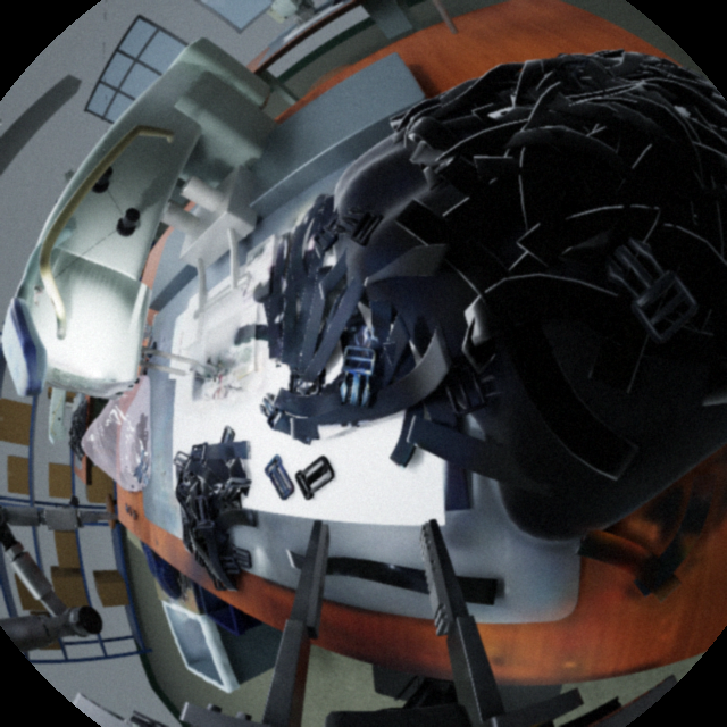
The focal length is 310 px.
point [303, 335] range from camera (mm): 304
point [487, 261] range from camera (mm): 136
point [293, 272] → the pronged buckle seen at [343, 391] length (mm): 170
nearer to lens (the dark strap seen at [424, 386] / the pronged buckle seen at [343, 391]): dark strap
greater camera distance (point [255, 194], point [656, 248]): point [255, 194]
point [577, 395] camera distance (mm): 108
